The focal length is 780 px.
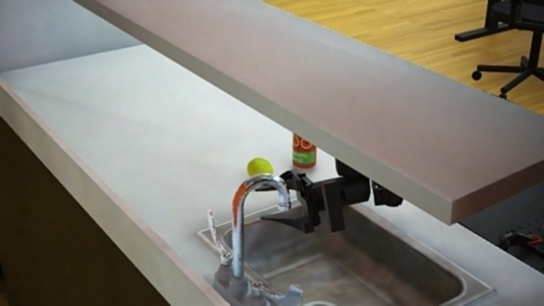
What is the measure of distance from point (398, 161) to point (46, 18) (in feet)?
6.291

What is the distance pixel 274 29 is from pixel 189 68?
145 millimetres

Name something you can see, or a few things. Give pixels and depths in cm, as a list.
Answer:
- faucet spout (235,219): 130.2 cm
- faucet handle (227,257): 139.4 cm

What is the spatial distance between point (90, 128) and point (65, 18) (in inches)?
23.93

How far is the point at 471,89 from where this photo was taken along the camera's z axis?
919mm

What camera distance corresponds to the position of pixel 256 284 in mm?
1322

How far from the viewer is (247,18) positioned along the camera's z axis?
118.6 cm

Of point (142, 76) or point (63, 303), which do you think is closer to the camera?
point (63, 303)

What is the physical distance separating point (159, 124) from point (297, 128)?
1.217m

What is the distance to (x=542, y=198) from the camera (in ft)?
5.931

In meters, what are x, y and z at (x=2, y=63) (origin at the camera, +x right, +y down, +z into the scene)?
(-0.834, -0.278, 2.424)

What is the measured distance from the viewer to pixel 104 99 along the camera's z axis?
2207mm

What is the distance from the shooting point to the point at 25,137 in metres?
1.940

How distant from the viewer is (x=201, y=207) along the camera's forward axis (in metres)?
1.677

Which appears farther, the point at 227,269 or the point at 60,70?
the point at 60,70

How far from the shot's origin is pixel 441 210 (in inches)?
28.32

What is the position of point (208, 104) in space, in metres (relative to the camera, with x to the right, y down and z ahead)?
(-0.177, -0.136, 2.182)

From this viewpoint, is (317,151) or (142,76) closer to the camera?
(317,151)
